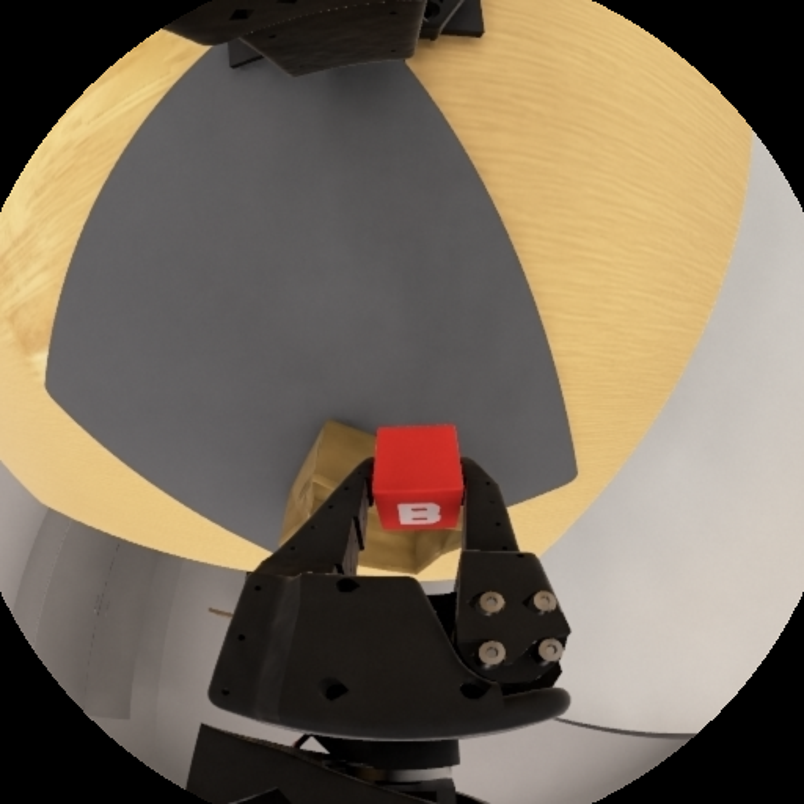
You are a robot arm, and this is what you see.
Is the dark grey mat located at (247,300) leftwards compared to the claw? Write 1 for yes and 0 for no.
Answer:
1
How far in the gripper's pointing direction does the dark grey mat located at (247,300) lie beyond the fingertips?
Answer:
roughly 1.6 inches
